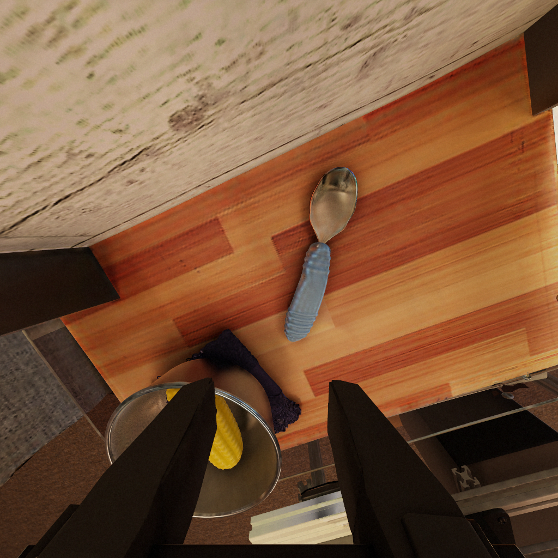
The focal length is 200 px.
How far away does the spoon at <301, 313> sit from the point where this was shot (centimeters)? 14.7 cm
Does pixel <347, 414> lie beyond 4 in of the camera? no
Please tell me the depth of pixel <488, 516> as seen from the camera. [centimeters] 21.9 cm
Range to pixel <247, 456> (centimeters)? 16.8 cm
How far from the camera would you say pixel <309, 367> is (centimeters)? 17.4 cm
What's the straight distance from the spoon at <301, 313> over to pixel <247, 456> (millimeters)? 134 mm
